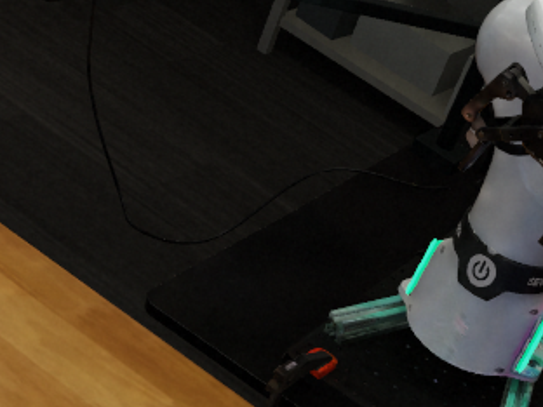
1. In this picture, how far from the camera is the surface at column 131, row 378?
1.59 m
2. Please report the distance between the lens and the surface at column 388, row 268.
1.92 m
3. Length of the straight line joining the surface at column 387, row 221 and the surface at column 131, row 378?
0.53 m
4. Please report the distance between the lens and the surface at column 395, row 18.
2.03 m
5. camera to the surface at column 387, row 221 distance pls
2.01 m
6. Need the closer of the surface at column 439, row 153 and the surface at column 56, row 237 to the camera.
the surface at column 439, row 153
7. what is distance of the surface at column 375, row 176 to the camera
2.09 m
